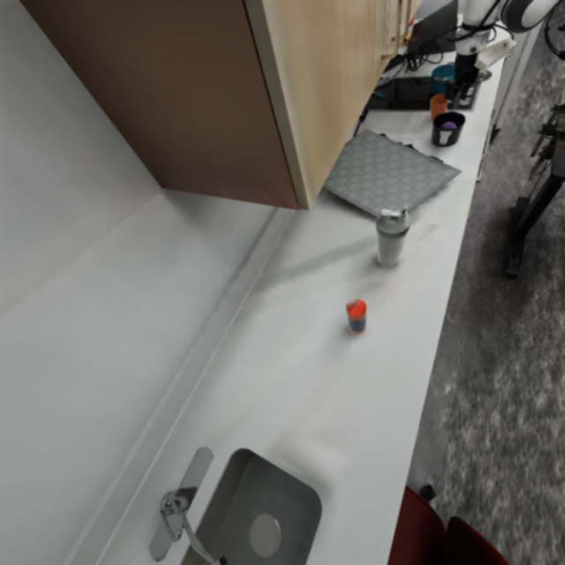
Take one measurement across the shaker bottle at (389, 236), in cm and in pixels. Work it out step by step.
True size ≈ 7.7 cm
Edges: (377, 236), (405, 236)
Size in the image = 405 − 377 = 28 px
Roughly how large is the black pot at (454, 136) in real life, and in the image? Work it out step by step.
True size ≈ 14.3 cm
Edges: (444, 147), (450, 111)
Size in the image = √((450 − 444)² + (147 − 111)²) = 36 px
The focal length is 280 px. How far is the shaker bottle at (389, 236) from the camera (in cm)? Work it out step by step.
Distance from the camera = focal length × true size / size in the image = 280 × 7.7 / 28 = 77.0 cm
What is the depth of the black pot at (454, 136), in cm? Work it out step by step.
Distance from the camera = focal length × true size / size in the image = 280 × 14.3 / 36 = 111.2 cm
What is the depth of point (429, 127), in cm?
122.8
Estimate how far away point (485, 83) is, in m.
1.289
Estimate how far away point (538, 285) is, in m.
1.617
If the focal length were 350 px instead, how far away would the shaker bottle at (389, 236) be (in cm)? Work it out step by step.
Distance from the camera = focal length × true size / size in the image = 350 × 7.7 / 28 = 96.2 cm
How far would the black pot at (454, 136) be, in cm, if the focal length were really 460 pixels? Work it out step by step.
Distance from the camera = focal length × true size / size in the image = 460 × 14.3 / 36 = 182.7 cm
